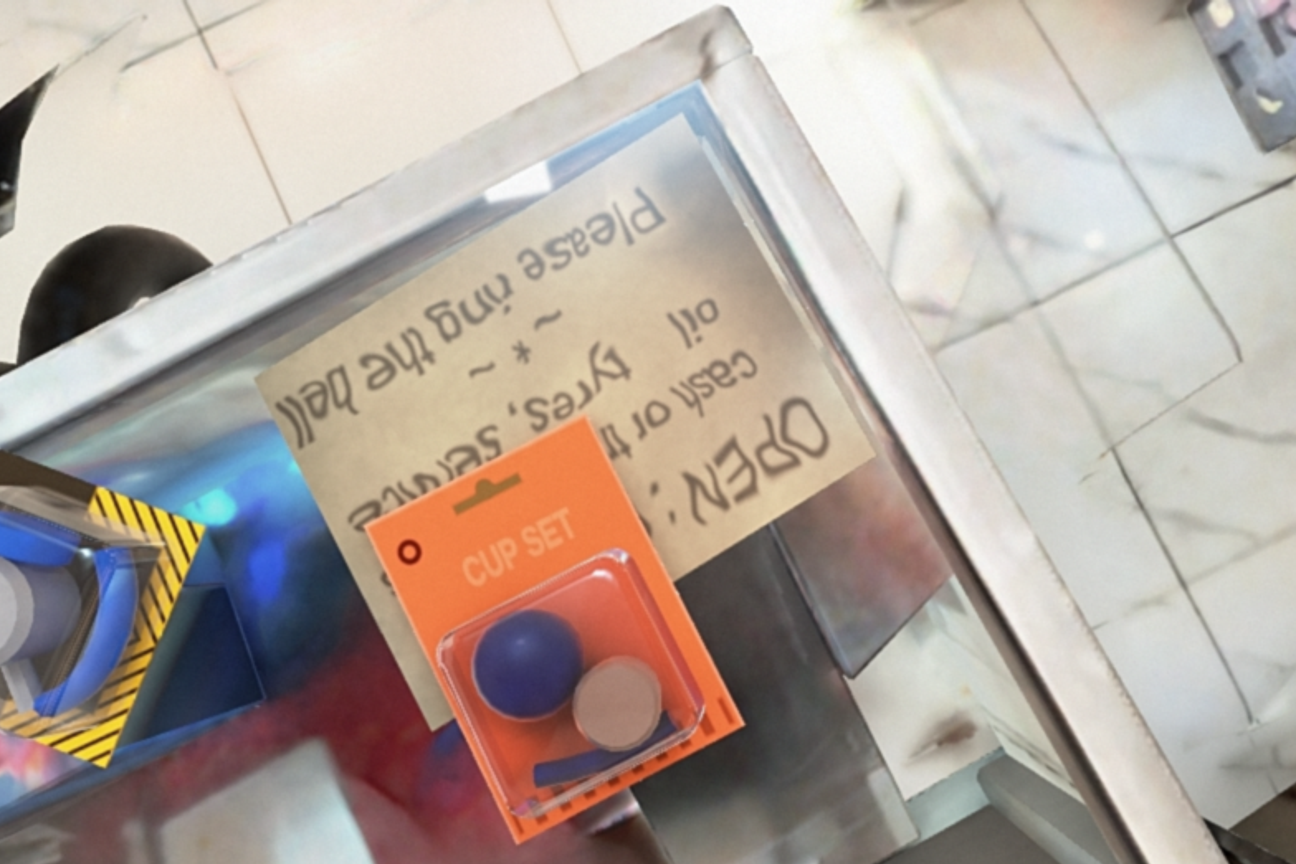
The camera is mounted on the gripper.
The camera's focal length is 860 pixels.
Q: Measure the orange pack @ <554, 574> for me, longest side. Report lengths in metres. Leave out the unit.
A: 0.120
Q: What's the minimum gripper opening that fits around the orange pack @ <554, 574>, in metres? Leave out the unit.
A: 0.082
